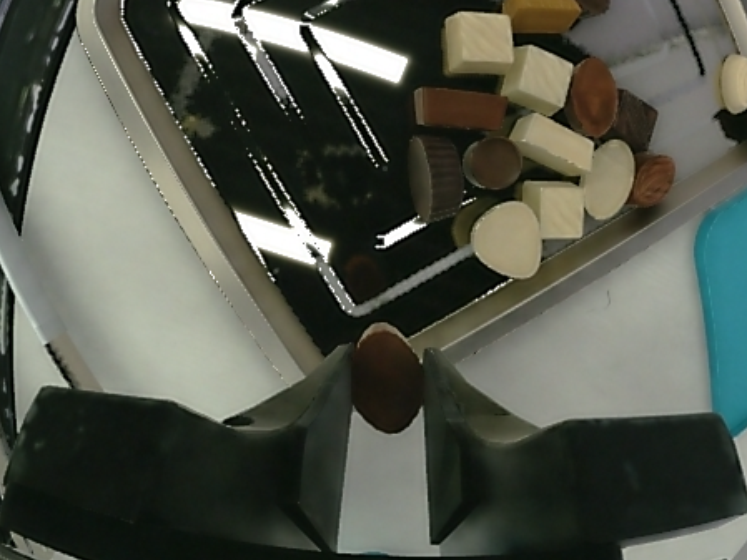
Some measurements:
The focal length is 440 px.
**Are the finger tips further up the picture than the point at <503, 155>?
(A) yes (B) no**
(B) no

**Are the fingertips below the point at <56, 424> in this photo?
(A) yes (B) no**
(B) no

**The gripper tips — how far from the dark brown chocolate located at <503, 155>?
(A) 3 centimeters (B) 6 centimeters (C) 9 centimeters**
(C) 9 centimeters

